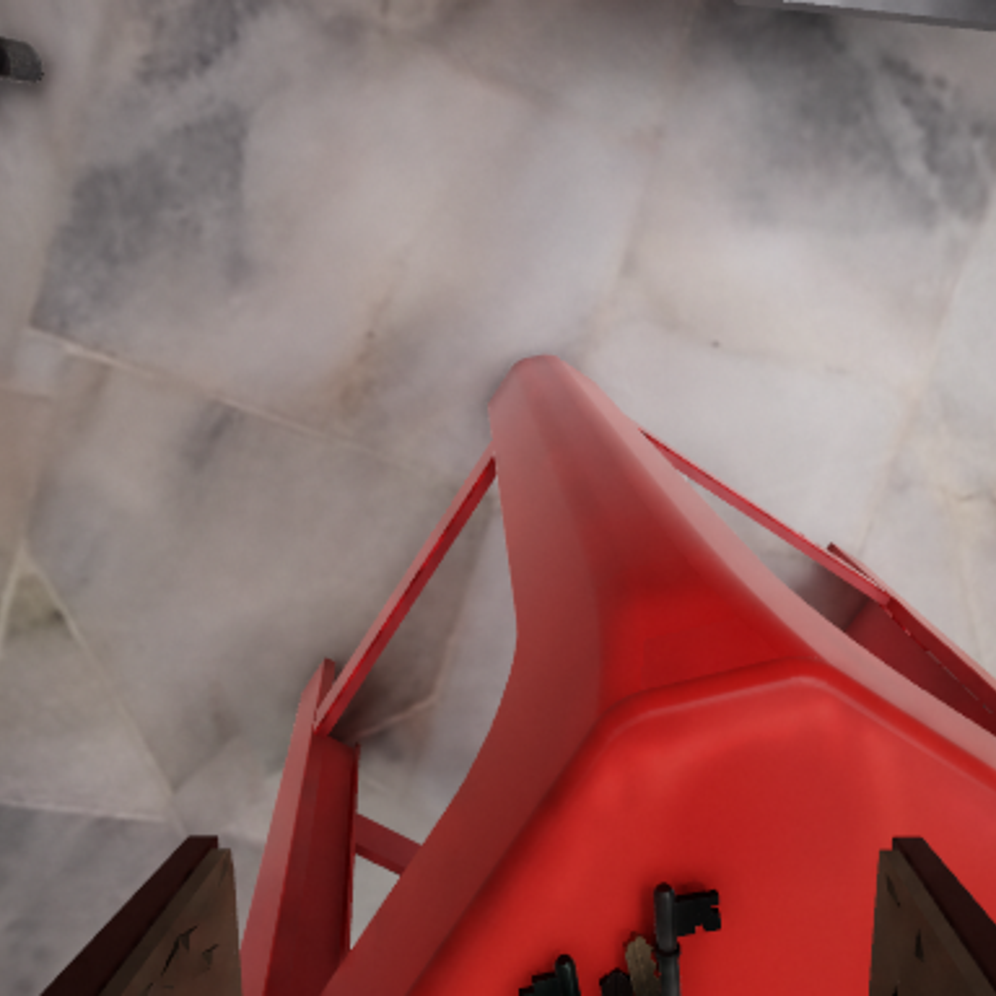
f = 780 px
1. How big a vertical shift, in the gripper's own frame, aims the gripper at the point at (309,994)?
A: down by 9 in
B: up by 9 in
A
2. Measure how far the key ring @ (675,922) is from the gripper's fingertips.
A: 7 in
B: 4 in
B
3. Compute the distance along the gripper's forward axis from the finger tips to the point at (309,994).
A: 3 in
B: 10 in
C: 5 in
B
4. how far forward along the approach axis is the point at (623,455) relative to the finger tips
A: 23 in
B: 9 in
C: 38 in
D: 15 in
B
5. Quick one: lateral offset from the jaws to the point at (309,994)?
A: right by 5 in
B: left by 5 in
B
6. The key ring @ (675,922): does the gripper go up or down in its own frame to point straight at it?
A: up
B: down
B
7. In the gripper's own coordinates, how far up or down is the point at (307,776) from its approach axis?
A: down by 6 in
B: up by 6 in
A
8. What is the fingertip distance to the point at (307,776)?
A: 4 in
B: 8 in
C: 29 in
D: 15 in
D
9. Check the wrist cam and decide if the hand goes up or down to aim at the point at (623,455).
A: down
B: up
B
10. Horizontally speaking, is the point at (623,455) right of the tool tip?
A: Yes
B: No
A
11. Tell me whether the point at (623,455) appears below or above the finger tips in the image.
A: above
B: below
A
